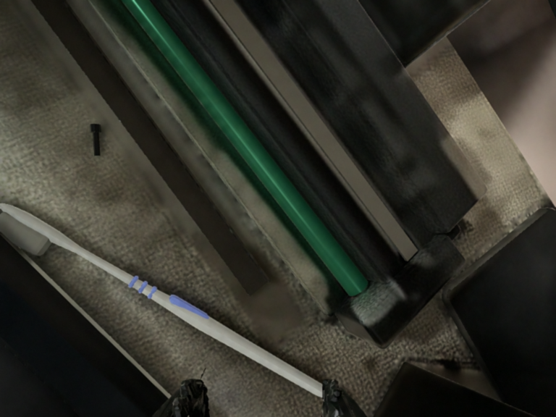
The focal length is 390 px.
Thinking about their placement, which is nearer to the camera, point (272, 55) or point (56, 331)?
point (56, 331)

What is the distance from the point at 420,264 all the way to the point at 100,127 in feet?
0.56

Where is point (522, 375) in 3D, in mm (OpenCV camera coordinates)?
(155, 106, 245)

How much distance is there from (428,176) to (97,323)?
171mm

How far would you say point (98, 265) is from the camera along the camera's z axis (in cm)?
17.6

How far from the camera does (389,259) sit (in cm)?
19.5

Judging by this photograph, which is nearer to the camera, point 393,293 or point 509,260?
point 393,293

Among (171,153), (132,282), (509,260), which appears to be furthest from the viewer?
(509,260)

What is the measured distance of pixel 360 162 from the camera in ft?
0.64

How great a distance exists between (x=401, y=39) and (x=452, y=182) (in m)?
0.08

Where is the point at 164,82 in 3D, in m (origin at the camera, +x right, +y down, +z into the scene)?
(-0.057, -0.063, 0.194)

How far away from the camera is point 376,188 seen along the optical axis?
0.648 ft

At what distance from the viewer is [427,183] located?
0.19m

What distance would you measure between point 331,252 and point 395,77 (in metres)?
0.09

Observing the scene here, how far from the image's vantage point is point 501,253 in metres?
0.25

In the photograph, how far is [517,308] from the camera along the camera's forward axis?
0.25 m

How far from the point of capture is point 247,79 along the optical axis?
0.599ft

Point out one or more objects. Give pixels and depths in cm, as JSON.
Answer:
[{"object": "dark brown strip", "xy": [220, 242], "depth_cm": 20.0}, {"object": "small black screw", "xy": [96, 144], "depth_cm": 18.6}]
